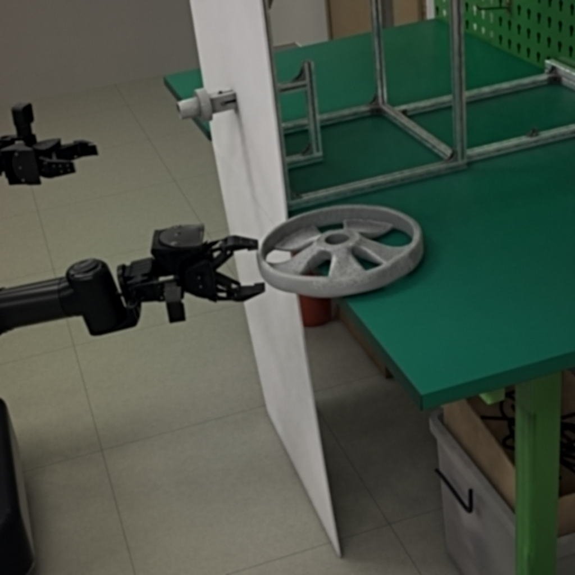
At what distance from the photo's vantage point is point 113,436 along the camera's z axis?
2.85m

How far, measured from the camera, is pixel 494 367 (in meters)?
1.45

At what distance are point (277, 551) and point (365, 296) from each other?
0.94 m

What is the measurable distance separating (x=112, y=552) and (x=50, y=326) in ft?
3.89

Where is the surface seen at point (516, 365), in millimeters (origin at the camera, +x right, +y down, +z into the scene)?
(326, 111, 1453)

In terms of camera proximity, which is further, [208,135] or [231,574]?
[208,135]

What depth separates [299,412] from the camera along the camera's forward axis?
231.8cm

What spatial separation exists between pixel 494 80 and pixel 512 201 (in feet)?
2.38

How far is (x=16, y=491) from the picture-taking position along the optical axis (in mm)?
2295

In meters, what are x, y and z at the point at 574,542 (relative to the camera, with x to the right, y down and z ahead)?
(0.504, 0.447, 1.787)

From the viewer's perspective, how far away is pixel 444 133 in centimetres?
227.9

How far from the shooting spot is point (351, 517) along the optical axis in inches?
96.56

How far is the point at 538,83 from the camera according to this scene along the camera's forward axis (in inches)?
97.50

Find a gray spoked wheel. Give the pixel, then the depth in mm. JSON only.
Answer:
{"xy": [340, 242], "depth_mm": 1813}

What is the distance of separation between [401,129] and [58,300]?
0.94 meters

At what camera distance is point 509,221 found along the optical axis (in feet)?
6.09

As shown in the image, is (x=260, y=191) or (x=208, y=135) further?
(x=208, y=135)

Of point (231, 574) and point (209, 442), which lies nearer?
point (231, 574)
